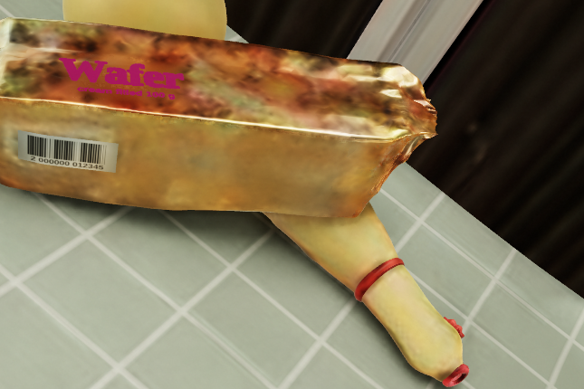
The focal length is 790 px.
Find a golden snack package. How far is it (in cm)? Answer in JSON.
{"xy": [63, 90], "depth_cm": 27.6}
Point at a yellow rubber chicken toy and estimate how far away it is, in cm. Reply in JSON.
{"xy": [405, 315], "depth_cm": 32.2}
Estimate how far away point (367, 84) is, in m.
0.314
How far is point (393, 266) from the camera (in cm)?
32.8
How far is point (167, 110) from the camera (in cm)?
28.1
